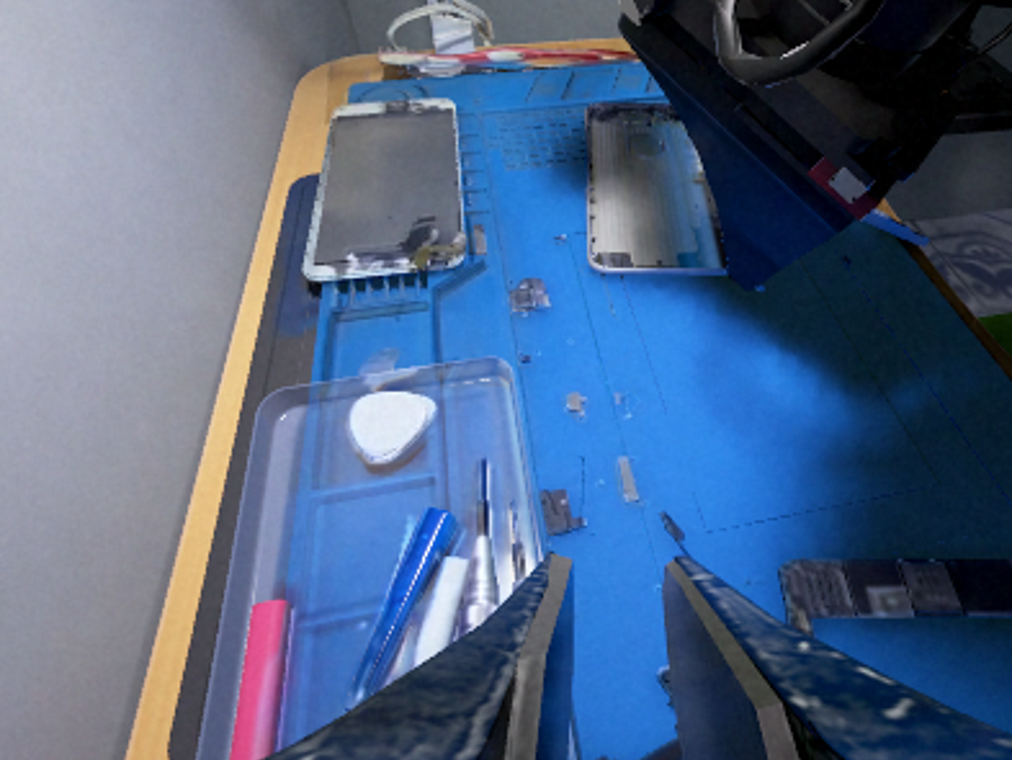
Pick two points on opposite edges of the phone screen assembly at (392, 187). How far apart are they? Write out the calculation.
True size: about 7.5 cm
Endpoints: (316, 193), (460, 183)
Size in the image = sqrt((460 - 316)^2 + (193 - 183)^2) = 144 px
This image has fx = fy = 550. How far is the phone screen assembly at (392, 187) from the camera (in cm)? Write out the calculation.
Distance from the camera = focal length * true size / size in the image = 550 * 7.5 / 144 = 28.6 cm
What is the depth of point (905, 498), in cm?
21.2
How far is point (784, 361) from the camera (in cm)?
25.0
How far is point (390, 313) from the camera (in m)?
0.259
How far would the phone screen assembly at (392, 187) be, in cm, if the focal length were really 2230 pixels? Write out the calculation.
Distance from the camera = focal length * true size / size in the image = 2230 * 7.5 / 144 = 116.1 cm
